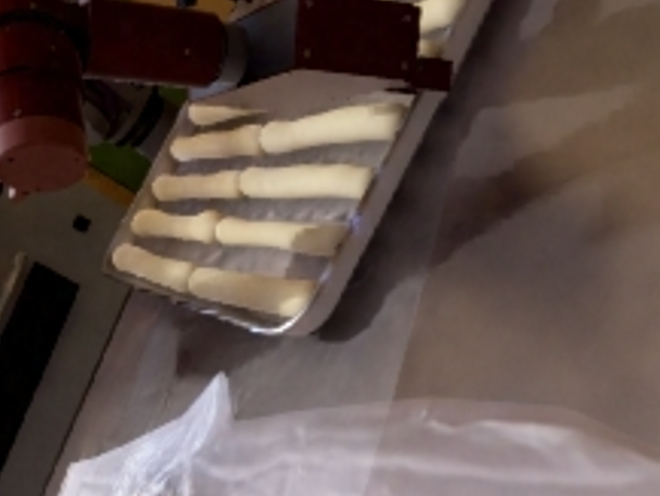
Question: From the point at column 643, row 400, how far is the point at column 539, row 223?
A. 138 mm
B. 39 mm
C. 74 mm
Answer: A

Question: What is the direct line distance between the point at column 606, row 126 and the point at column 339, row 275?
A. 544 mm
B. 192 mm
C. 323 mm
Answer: B

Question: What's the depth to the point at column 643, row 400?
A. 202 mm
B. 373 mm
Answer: B

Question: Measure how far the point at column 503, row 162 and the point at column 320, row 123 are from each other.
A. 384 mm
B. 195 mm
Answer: B

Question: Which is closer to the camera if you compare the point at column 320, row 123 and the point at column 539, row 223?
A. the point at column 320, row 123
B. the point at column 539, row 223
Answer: B

